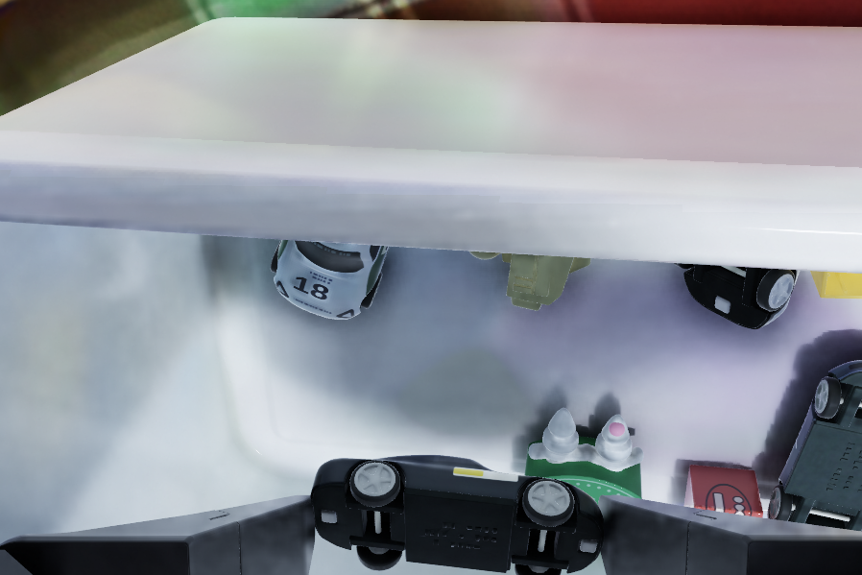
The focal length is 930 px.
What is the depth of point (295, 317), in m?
0.258
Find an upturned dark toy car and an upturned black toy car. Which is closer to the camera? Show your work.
Upturned dark toy car: pixel (848, 477), depth ≈ 23.3 cm
Upturned black toy car: pixel (479, 525), depth ≈ 18.7 cm
Comparison: 18.7 < 23.3
Closer: upturned black toy car
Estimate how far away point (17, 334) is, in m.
0.175
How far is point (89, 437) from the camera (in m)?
0.203
